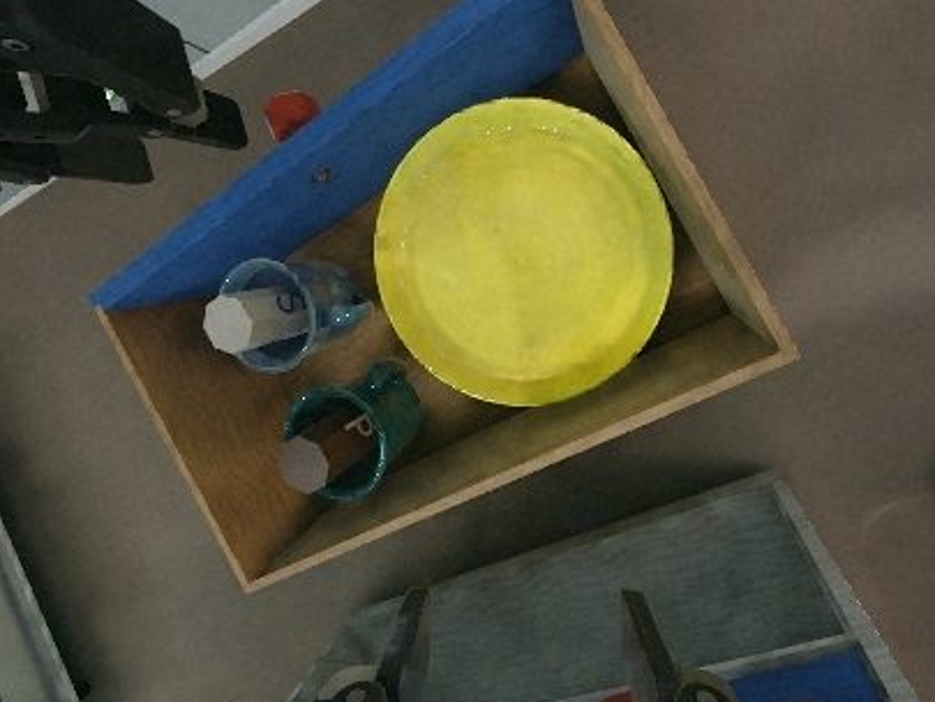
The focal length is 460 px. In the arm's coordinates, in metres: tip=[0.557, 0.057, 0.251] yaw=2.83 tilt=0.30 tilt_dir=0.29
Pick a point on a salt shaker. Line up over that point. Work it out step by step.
Salt shaker: at (238, 329)
Going straight down, the gripper lands at: (587, 392)
Gap right in the image ≈ -0.199 m
Gap up in the image ≈ 0.058 m
Image right, in the arm's axes = (cos(yaw), sin(yaw)) = (cos(2.83), sin(2.83)) = (-0.952, 0.307)
Image up, in the arm's axes = (-sin(yaw), cos(yaw)) = (-0.307, -0.952)
Move = gap right × image right + gap up × image up = -0.199 × (-0.952, 0.307) + 0.058 × (-0.307, -0.952) = (0.172, -0.116) m
Target = tip + move = (0.557, 0.057) + (0.172, -0.116) = (0.729, -0.059) m
Distance to move = √(0.172² + (-0.116)²) = 0.207 m
Lined up before moving (within 0.02 m)? 0.207 ≥ 0.02, so no
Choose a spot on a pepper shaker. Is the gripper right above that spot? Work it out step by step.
Pepper shaker: at (303, 465)
Going straight down, the gripper lands at: (587, 392)
Gap right in the image ≈ -0.159 m
Gap up in the image ≈ -0.024 m
Image right, in the arm's axes = (cos(yaw), sin(yaw)) = (cos(2.83), sin(2.83)) = (-0.952, 0.307)
Image up, in the arm's axes = (-sin(yaw), cos(yaw)) = (-0.307, -0.952)
Move = gap right × image right + gap up × image up = -0.159 × (-0.952, 0.307) + (-0.024) × (-0.307, -0.952) = (0.159, -0.026) m
Target = tip + move = (0.557, 0.057) + (0.159, -0.026) = (0.716, 0.031) m
Distance to move = √(0.159² + (-0.026)²) = 0.161 m
Lined up (within 0.02 m)? 0.161 ≥ 0.02, so no
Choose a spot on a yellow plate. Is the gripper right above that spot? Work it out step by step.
Yellow plate: at (499, 213)
Going straight down, the gripper lands at: (587, 392)
Gap right in the image ≈ -0.055 m
Gap up in the image ≈ 0.127 m
Image right, in the arm's axes = (cos(yaw), sin(yaw)) = (cos(2.83), sin(2.83)) = (-0.952, 0.307)
Image up, in the arm's axes = (-sin(yaw), cos(yaw)) = (-0.307, -0.952)
Move = gap right × image right + gap up × image up = -0.055 × (-0.952, 0.307) + 0.127 × (-0.307, -0.952) = (0.013, -0.138) m
Target = tip + move = (0.557, 0.057) + (0.013, -0.138) = (0.570, -0.081) m
Distance to move = √(0.013² + (-0.138)²) = 0.139 m
Lined up (within 0.02 m)? 0.139 ≥ 0.02, so no
